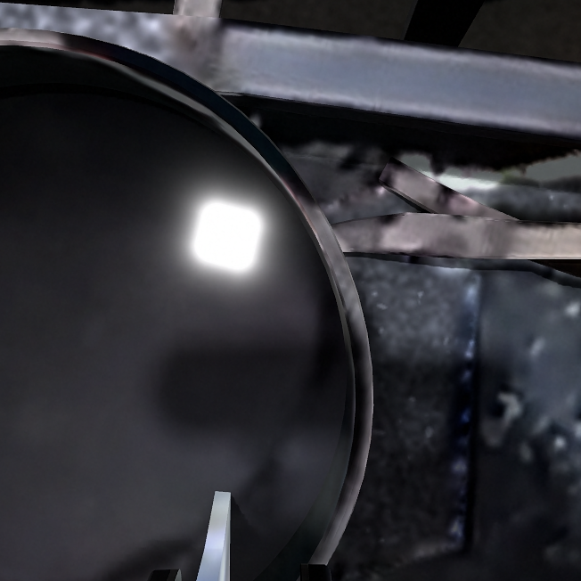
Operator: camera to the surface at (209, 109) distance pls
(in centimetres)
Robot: 17.0
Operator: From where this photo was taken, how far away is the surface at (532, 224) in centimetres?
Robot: 30.6
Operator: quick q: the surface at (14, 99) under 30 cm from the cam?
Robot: yep
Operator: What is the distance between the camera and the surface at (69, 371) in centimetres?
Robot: 20.4
